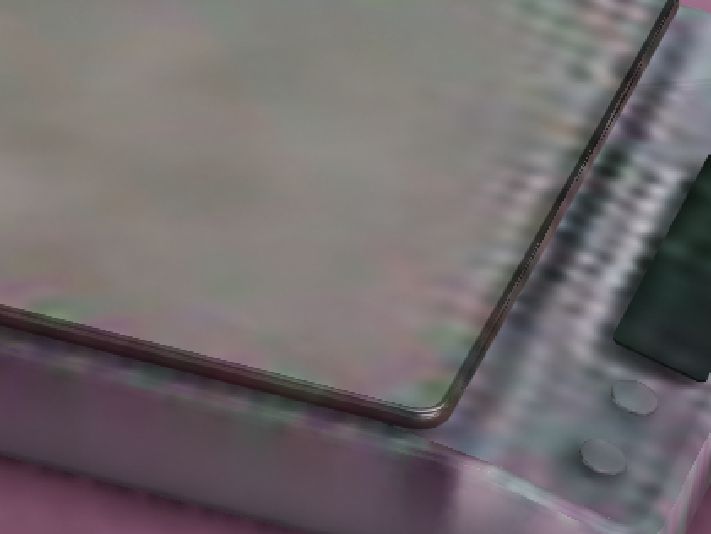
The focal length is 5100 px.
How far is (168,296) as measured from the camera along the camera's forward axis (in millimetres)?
580

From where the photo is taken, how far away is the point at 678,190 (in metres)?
0.615

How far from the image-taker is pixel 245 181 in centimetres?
60.0

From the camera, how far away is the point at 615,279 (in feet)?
1.966

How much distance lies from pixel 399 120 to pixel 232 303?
1.70 inches

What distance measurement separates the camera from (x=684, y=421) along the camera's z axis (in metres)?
0.579

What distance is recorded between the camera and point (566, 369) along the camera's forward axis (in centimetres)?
58.4

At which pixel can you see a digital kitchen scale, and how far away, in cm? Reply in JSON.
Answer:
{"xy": [477, 316], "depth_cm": 58.0}

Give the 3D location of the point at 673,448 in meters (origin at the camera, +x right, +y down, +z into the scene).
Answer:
(0.036, 0.020, 0.575)

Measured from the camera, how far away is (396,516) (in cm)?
57.0

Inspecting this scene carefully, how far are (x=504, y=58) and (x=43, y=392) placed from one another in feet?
0.268

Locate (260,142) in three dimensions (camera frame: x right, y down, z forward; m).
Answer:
(-0.011, -0.015, 0.606)

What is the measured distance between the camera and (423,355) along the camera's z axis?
0.574 m

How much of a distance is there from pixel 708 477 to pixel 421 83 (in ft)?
0.216
